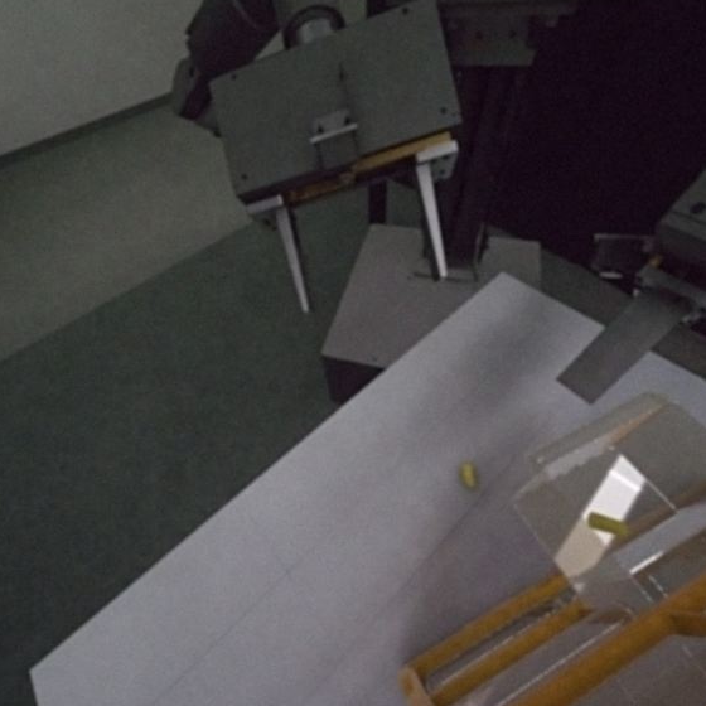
What's the difference between how far pixel (160, 465) is and how far pixel (440, 651) is from the camera?
Options: 57.0 in | 16.3 in | 30.4 in
30.4 in
What's the difference between how far pixel (281, 370) is and how far pixel (366, 354) is from the camera?
Options: 14.6 in | 9.4 in
14.6 in
What's the difference between how far pixel (315, 248) is and how far pixel (93, 499) is from the camera?
Options: 80.0 in | 144.1 in | 24.6 in | 44.4 in
24.6 in
